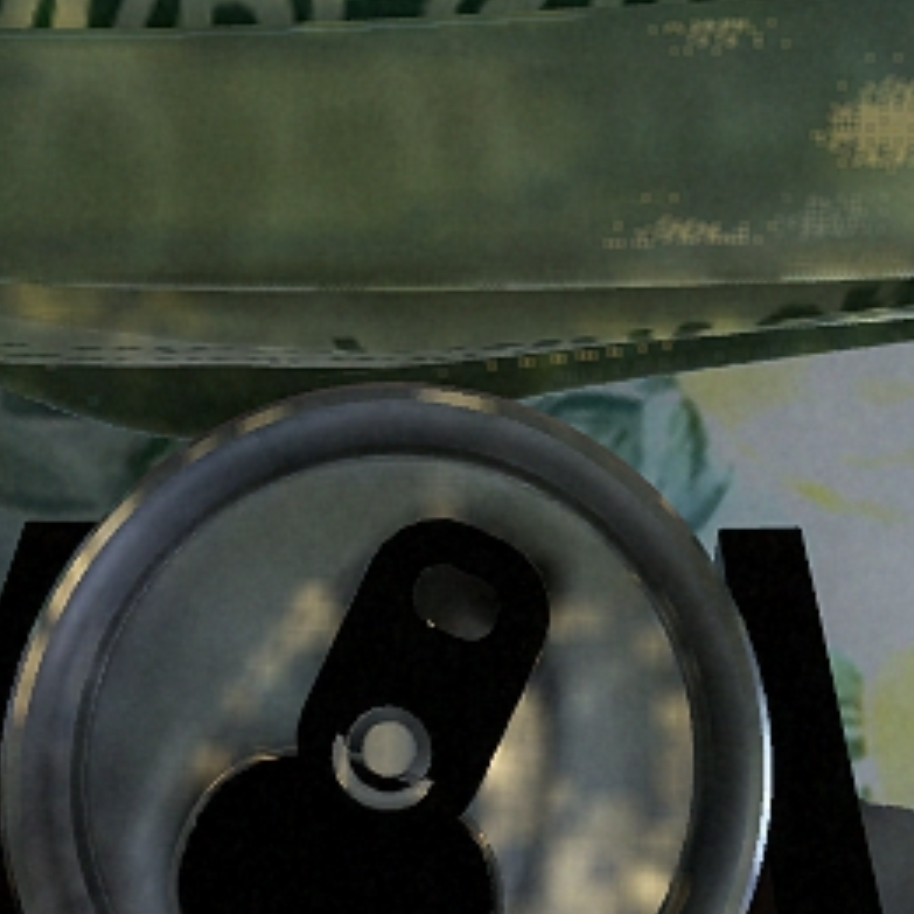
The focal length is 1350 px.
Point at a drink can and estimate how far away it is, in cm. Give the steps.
Location: (383, 894)
Opposite edges: (0, 780), (770, 780)
Size in the image = 770 - 0 = 770 px
Real size ≈ 5.4 cm
Depth = focal length · real size / size in the image = 1350 · 5.4 / 770 = 9.5 cm
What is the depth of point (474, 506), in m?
0.104
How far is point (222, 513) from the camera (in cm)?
10.4
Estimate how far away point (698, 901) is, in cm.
9.6
